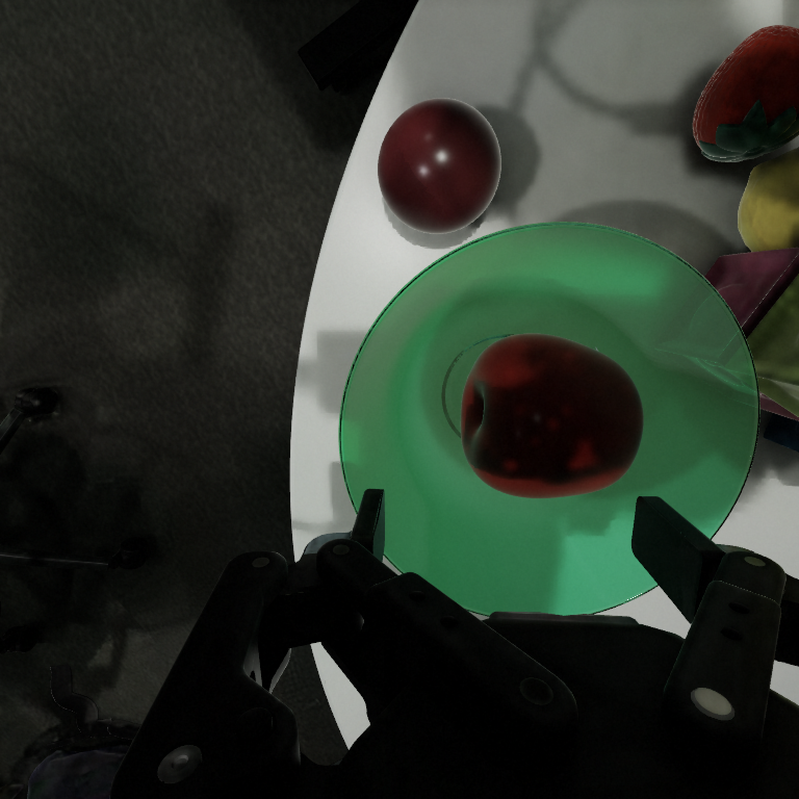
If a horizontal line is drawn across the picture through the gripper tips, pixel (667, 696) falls below it.
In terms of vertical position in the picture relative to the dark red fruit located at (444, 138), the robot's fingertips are further down.
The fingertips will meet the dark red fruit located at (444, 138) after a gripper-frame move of 0.022 m to the left, 0.133 m up and 0.030 m forward.
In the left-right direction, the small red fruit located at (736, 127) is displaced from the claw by 0.097 m to the right.
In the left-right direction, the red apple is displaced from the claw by 0.024 m to the right.
